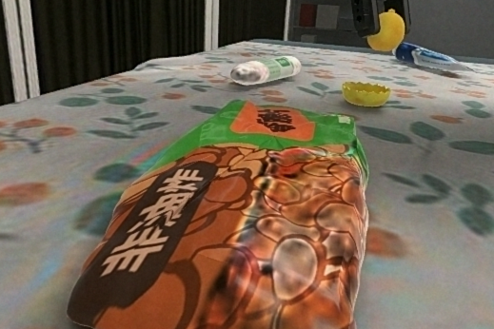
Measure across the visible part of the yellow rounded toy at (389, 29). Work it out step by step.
Real size ≈ 3.5 cm
Edge pixels: (379, 50), (397, 14)
Size in the image = √((397 - 379)² + (50 - 14)²) = 40 px
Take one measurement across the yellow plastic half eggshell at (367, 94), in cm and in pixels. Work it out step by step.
Real size ≈ 4.4 cm
Edge pixels: (342, 92), (389, 96)
Size in the image = √((389 - 342)² + (96 - 92)²) = 47 px
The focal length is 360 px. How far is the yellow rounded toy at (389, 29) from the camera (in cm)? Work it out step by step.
Distance from the camera = focal length · real size / size in the image = 360 · 3.5 / 40 = 31.5 cm
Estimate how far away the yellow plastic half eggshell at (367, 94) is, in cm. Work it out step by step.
Distance from the camera = focal length · real size / size in the image = 360 · 4.4 / 47 = 33.7 cm
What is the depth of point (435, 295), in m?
0.12
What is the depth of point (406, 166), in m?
0.23
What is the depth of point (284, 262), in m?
0.10
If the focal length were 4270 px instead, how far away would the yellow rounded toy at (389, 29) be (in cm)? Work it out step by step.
Distance from the camera = focal length · real size / size in the image = 4270 · 3.5 / 40 = 373.6 cm
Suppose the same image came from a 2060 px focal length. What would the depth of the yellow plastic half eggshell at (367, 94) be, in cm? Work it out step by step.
Distance from the camera = focal length · real size / size in the image = 2060 · 4.4 / 47 = 192.9 cm
